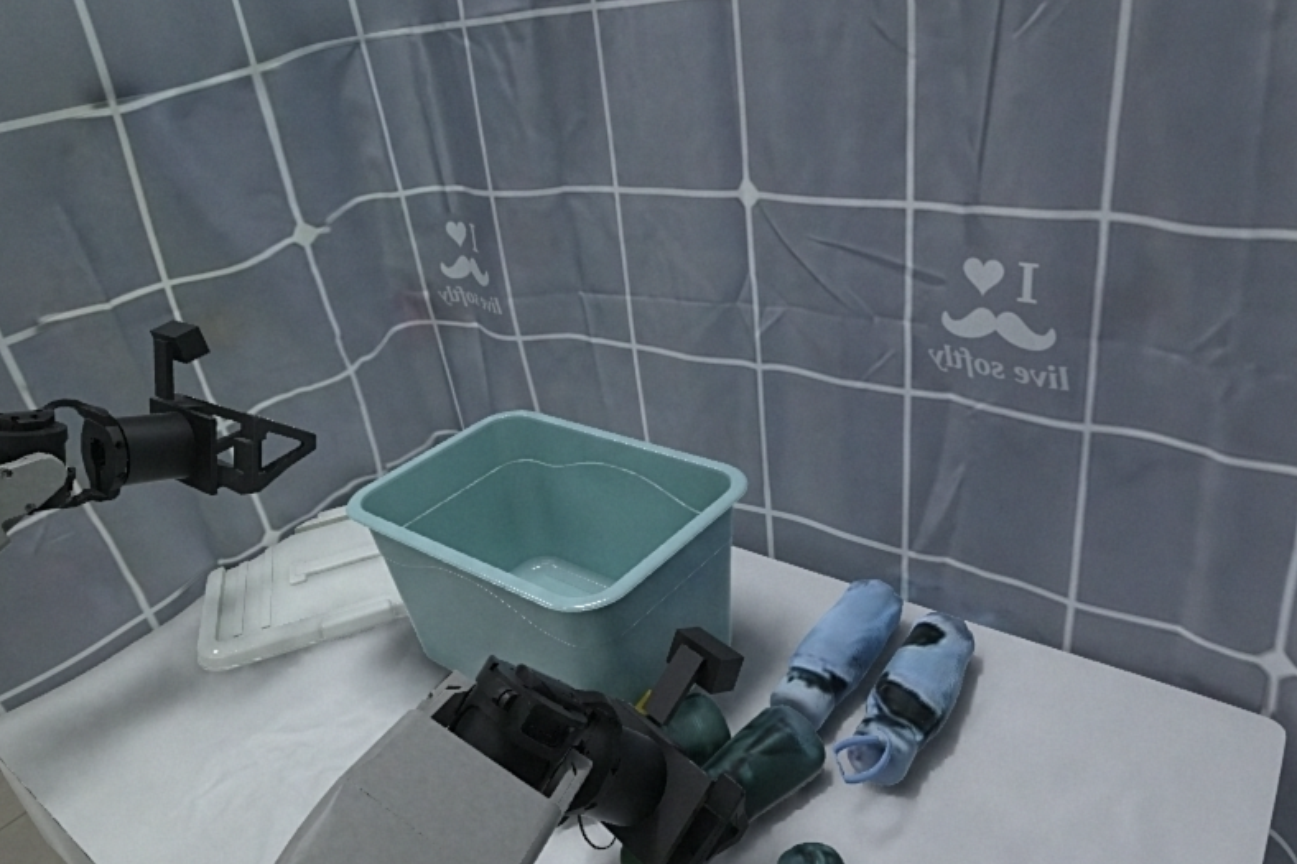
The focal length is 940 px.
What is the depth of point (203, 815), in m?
0.77
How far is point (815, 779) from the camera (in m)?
0.72
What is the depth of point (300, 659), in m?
0.93
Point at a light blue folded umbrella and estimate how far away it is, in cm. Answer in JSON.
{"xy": [812, 682], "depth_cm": 74.8}
